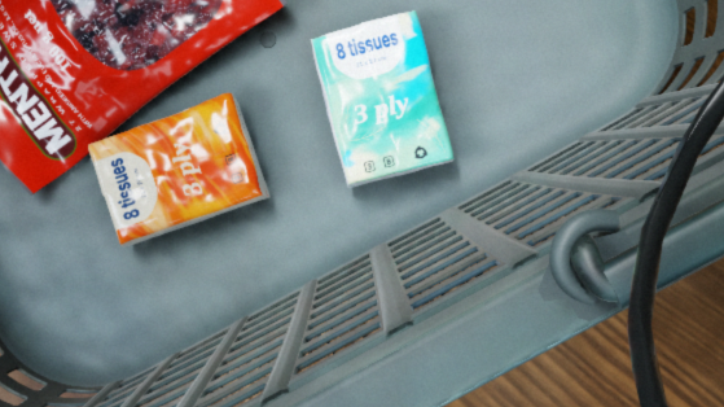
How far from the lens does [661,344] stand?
0.50m

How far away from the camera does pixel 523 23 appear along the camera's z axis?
1.585 ft

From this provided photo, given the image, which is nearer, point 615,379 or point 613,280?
point 613,280

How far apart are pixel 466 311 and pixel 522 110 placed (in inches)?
10.32

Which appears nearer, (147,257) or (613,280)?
(613,280)

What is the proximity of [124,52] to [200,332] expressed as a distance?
0.451 feet

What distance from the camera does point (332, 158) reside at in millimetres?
484

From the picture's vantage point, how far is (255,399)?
260mm

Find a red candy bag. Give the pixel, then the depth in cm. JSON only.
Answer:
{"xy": [49, 38], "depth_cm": 46.5}

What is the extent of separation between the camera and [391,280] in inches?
13.27

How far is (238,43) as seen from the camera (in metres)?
0.49

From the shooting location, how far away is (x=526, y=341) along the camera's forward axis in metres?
0.23

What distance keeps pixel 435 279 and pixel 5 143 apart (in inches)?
10.50

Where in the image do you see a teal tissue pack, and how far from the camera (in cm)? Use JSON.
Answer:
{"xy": [378, 139], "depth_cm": 45.8}

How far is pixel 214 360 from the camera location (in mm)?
371

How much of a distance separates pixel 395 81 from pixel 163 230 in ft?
0.42

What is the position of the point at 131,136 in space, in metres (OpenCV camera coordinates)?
(-0.107, -0.031, 0.462)

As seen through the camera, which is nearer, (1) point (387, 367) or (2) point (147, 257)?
(1) point (387, 367)

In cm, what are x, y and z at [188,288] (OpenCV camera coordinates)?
(-8.4, 4.1, 48.5)

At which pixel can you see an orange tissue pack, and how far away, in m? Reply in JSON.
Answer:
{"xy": [189, 179], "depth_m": 0.460}
